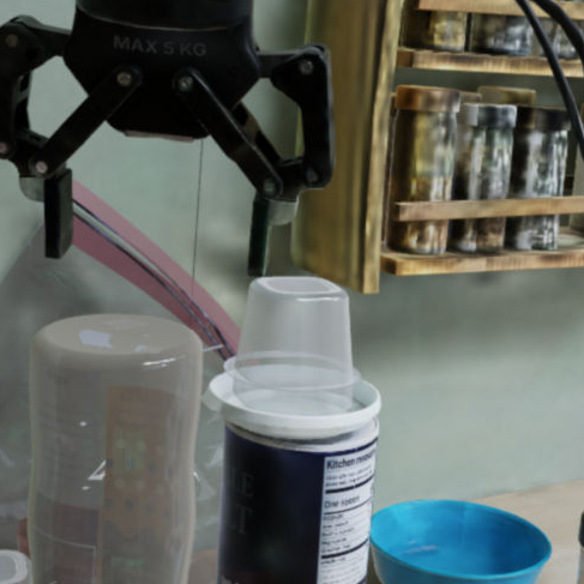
(1) Determine the distance from the tall translucent jar at (88, 487) to the blue bowl at (437, 542).
Solution: around 339 millimetres
(2) Tell me how far into the scene the tall translucent jar at (88, 487) sits, measured from the camera.
Solution: around 548 millimetres
(3) Compute the depth of the blue bowl at (437, 542) in camera coordinates.
Solution: around 817 millimetres
